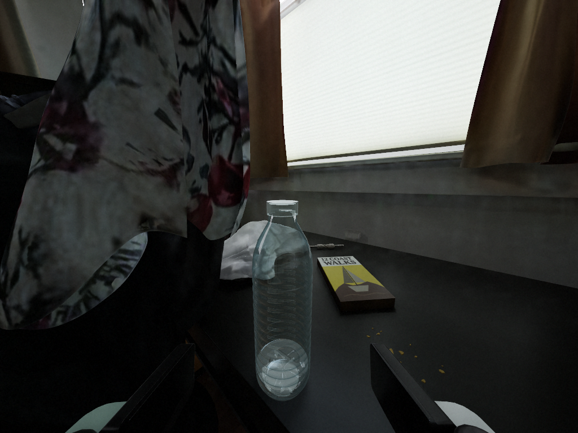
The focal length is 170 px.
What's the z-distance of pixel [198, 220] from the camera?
I'd say 20 cm.
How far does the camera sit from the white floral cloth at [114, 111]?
11 cm from the camera.
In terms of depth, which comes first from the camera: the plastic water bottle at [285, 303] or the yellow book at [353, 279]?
The plastic water bottle, I think.
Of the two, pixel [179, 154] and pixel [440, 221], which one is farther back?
Pixel [440, 221] is the more distant one.
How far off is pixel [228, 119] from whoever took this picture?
15 cm.
